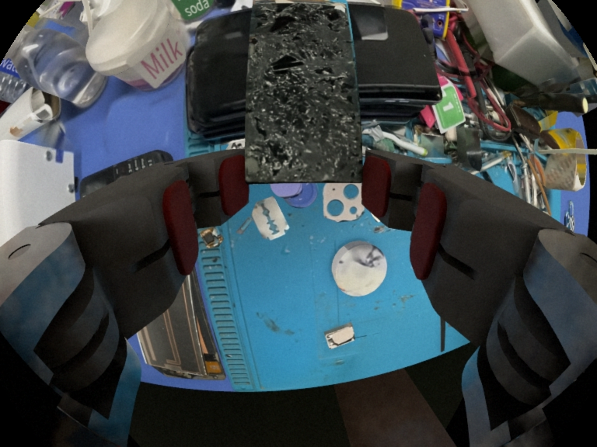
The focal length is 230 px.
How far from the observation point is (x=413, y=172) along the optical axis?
3.81 inches

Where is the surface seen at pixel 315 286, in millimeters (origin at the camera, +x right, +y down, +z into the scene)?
(15, 56, 199)

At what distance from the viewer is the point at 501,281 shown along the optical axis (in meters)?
0.04

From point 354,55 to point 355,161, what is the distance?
7.3cm

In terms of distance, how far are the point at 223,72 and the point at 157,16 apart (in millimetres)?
69

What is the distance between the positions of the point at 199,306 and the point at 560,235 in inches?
9.13

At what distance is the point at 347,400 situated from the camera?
33.7cm

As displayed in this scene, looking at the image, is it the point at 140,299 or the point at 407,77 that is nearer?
the point at 140,299

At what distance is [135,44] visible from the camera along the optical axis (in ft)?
0.30

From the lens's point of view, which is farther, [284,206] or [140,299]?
[284,206]

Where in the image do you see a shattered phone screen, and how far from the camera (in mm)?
(295,95), 123 mm

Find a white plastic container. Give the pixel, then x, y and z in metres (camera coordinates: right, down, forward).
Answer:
(129,50), at (-0.110, -0.113, 0.093)

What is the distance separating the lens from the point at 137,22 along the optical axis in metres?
0.09

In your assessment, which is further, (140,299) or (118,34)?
(118,34)

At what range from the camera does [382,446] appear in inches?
8.12

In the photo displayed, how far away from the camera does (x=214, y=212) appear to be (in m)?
0.11

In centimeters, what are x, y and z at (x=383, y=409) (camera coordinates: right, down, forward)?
(13.5, 29.5, 26.9)

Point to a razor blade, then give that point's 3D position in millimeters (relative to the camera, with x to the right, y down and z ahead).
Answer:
(278, 227), at (-16, 3, 188)

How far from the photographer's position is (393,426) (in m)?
0.23

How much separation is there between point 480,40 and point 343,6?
178 mm

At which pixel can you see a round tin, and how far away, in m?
[368,263], 0.184 m
